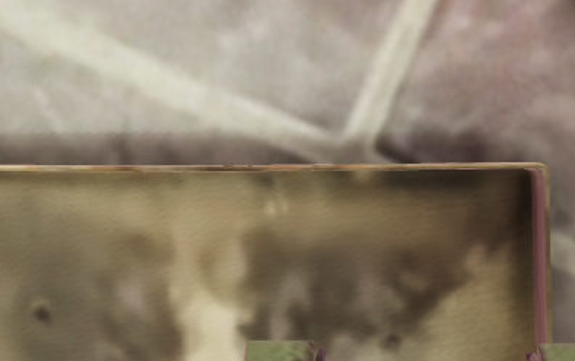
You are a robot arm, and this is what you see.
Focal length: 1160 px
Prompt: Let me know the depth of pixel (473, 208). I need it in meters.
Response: 0.264 meters from the camera.

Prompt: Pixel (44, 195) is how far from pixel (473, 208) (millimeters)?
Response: Around 99 millimeters.

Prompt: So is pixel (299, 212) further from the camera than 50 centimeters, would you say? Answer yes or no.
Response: no

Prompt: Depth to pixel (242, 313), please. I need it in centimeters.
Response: 26.7 centimeters, roughly.

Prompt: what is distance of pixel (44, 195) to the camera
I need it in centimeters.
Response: Close to 26.8 centimeters.

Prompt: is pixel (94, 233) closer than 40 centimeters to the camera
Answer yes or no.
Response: yes

